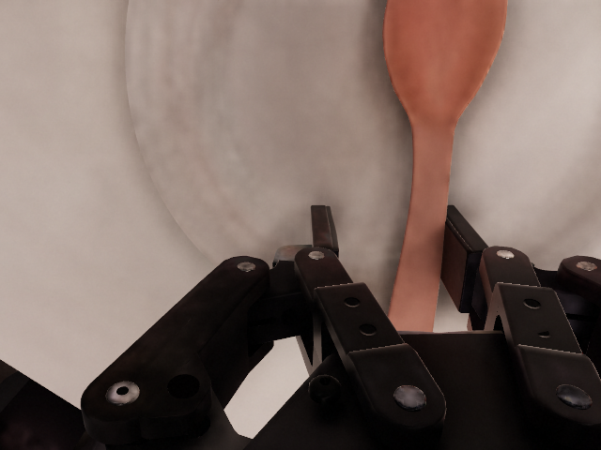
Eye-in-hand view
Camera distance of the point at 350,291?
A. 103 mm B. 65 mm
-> A.
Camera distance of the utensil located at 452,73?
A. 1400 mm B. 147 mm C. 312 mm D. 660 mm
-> B.
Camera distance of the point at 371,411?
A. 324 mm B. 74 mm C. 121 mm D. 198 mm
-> B.
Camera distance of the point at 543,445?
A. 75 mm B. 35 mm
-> A.
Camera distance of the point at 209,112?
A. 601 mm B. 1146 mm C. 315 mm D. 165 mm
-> D.
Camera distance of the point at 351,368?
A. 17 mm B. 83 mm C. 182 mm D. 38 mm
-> B.
